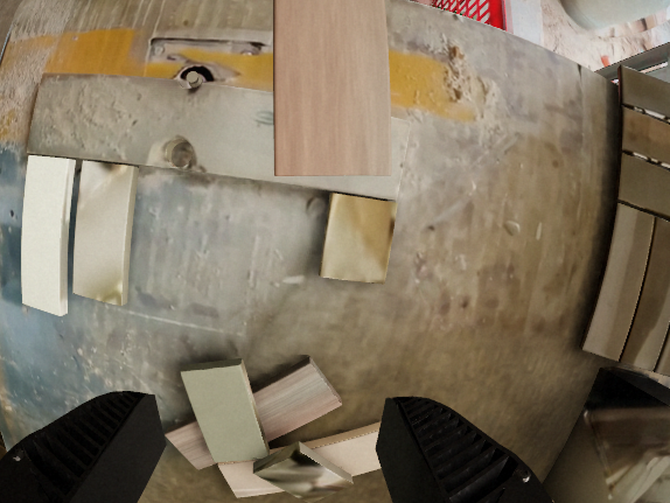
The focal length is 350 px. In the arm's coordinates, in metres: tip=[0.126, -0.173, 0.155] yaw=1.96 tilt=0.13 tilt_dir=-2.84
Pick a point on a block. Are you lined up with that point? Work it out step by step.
Block: at (285, 467)
Going straight down, the gripper lands at: (282, 289)
Offset right in the picture ≈ 0.001 m
Offset up in the picture ≈ -0.137 m
Picture right, in the arm's axes = (cos(yaw), sin(yaw)) = (cos(1.96), sin(1.96)) = (-0.379, 0.925)
Picture up, in the arm's axes = (-sin(yaw), cos(yaw)) = (-0.925, -0.379)
Move = offset right × picture right + offset up × picture up = 0.001 × (-0.379, 0.925) + (-0.137) × (-0.925, -0.379) = (0.126, 0.053) m
Target = tip + move = (0.126, -0.173) + (0.126, 0.053) = (0.252, -0.120) m
Distance to move = √(0.126² + 0.053²) = 0.137 m
Lined up (within 0.02 m)? 0.137 ≥ 0.02, so no
